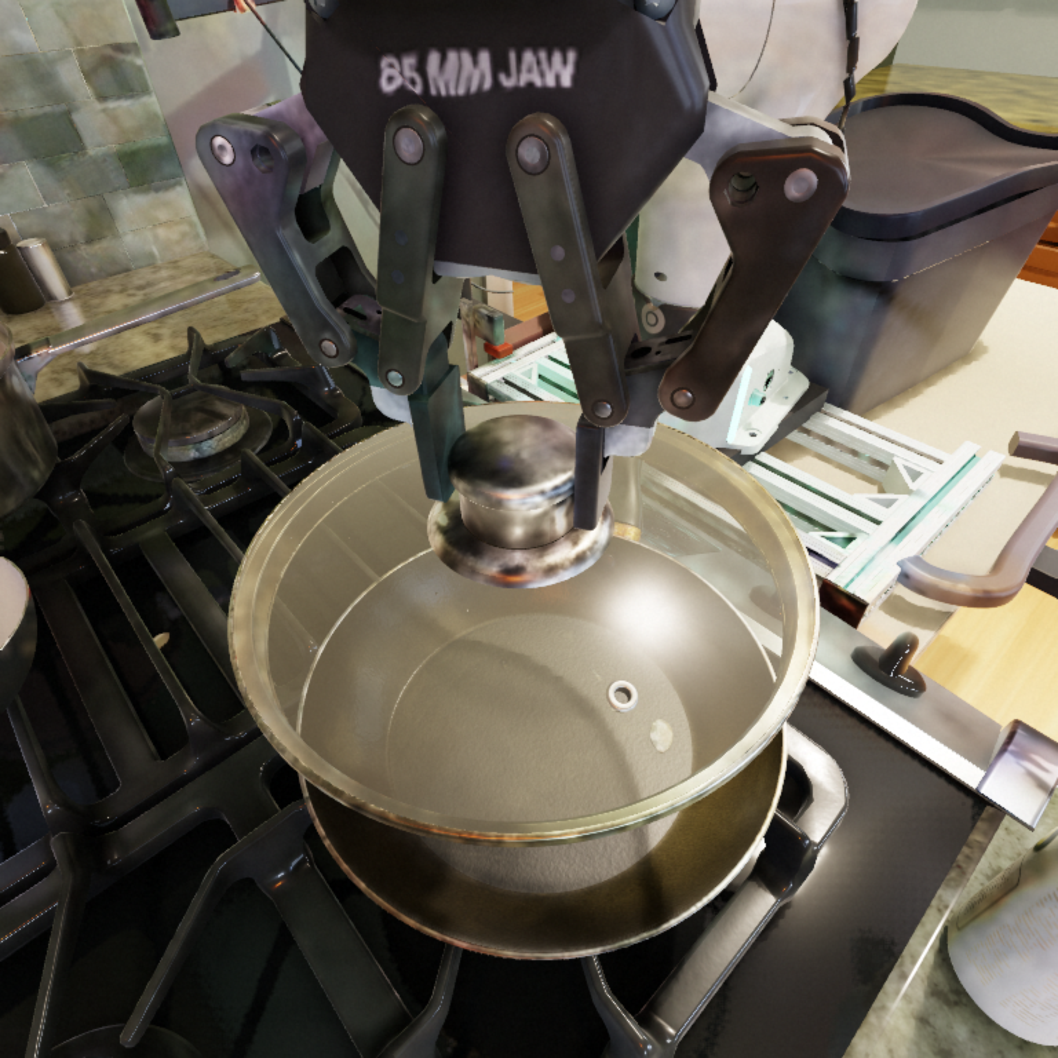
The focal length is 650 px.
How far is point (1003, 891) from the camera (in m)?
0.25
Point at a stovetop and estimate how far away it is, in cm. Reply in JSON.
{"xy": [374, 1000], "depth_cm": 25.5}
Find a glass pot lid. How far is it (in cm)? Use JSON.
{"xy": [507, 644], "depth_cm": 18.0}
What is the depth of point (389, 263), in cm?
14.6
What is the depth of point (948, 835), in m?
0.32
